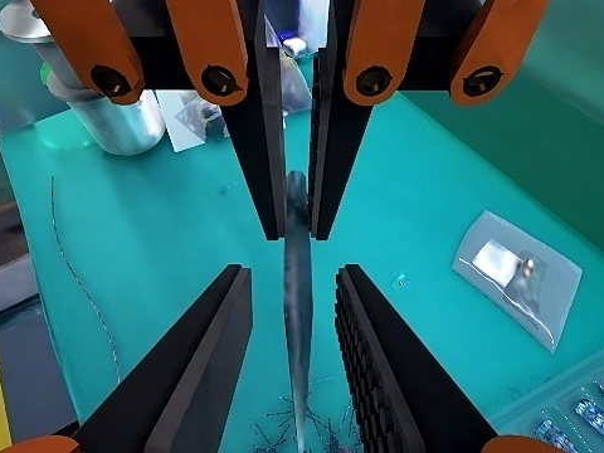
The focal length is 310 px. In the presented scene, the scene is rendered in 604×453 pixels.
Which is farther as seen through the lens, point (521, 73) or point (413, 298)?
point (521, 73)

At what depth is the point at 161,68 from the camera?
57mm

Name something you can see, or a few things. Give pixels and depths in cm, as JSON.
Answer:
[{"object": "tweezers", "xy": [293, 279], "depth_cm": 10.5}]

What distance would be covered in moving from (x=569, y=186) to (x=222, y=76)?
294 millimetres

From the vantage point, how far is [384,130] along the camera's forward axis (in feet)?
0.888

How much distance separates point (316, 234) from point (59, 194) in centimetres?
22.5

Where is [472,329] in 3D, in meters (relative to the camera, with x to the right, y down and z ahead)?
(0.104, 0.063, 0.191)

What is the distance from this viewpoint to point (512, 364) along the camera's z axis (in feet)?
0.596

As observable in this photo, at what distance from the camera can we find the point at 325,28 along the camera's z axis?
304mm

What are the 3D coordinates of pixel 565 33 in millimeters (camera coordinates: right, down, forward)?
(294, -215, 350)

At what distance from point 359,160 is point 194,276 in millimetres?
154

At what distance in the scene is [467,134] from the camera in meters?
0.272

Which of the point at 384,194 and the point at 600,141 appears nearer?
the point at 384,194

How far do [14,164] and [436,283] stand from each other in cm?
33.4

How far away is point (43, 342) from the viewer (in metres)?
0.884

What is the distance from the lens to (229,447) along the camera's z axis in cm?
16.0

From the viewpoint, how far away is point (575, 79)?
0.311m

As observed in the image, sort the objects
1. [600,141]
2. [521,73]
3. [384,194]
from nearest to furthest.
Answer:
[384,194]
[600,141]
[521,73]
